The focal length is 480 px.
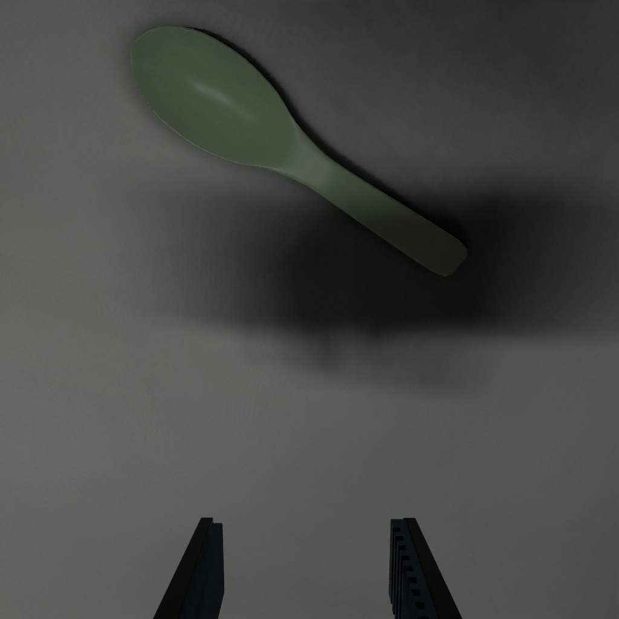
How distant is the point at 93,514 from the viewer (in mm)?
314

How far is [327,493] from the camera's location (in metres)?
0.300

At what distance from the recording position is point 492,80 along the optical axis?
179mm

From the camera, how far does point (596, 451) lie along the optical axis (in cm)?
27.8

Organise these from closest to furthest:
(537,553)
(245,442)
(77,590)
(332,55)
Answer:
(332,55), (245,442), (537,553), (77,590)

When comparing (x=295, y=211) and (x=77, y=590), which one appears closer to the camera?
(x=295, y=211)

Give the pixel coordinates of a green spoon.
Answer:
(191, 70)

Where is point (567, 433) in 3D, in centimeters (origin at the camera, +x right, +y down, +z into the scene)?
(14.7, 7.1, 27.1)

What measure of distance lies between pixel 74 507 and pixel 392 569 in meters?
0.255

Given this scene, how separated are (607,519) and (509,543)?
0.064 metres

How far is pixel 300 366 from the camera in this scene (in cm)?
24.9

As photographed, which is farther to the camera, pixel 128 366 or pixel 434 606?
pixel 128 366

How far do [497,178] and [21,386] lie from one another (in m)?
0.261

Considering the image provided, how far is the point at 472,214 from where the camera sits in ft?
0.676

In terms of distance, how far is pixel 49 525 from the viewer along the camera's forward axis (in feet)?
1.053

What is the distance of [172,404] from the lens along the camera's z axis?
264mm

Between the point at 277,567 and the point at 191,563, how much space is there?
25.4 cm

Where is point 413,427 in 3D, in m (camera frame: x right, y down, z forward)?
(0.059, 0.067, 0.271)
